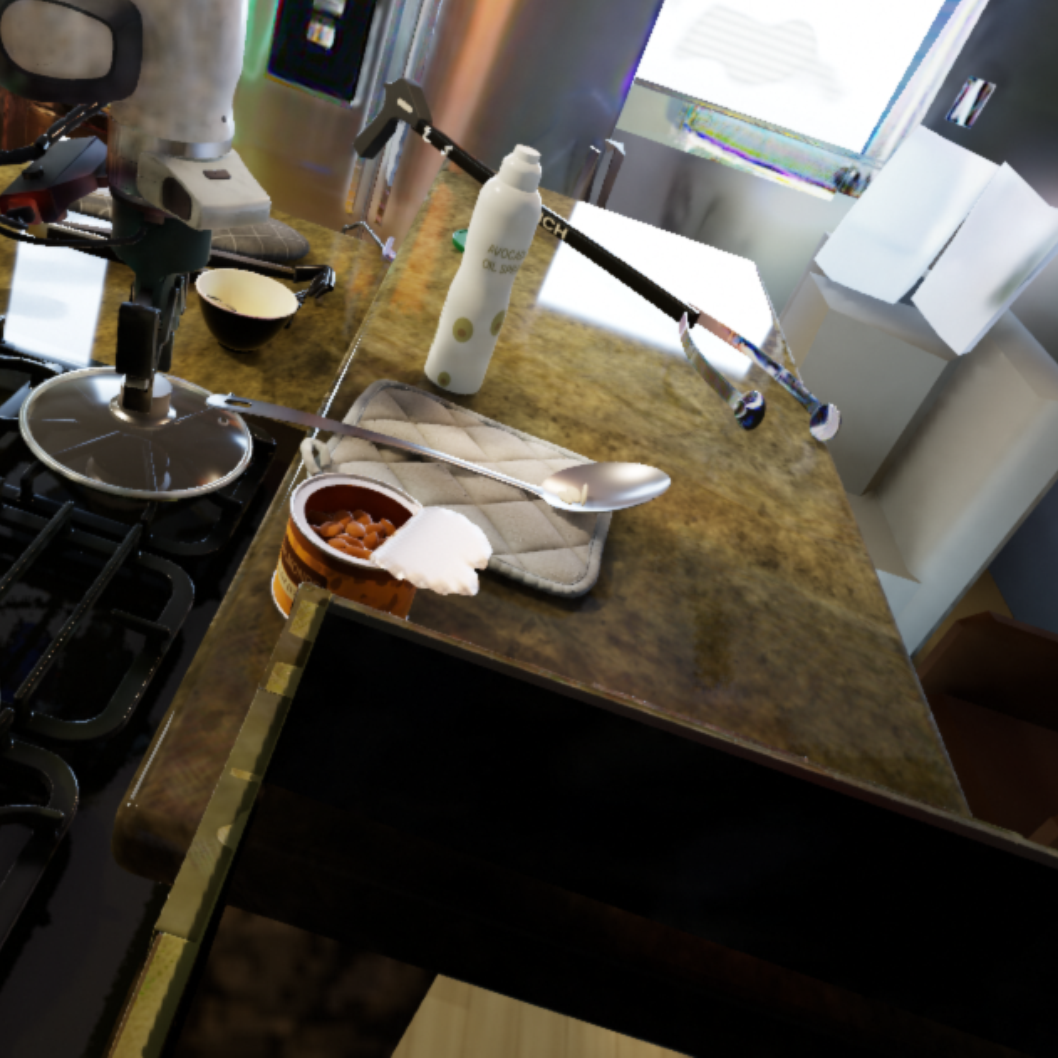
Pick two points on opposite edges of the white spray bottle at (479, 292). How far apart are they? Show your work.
Real size: about 20.4 cm
Endpoints: (447, 390), (528, 147)
Size in pixels = sqrt((528 - 447)^2 + (390 - 147)^2) = 256 px
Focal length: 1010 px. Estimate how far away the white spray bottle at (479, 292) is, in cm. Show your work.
Distance from the camera = focal length * real size / size in pixels = 1010 * 20.4 / 256 = 80.5 cm
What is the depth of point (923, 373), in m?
2.243
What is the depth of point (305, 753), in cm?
47.0
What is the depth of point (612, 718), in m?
0.423
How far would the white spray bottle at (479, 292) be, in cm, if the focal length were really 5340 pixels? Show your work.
Distance from the camera = focal length * real size / size in pixels = 5340 * 20.4 / 256 = 425.5 cm
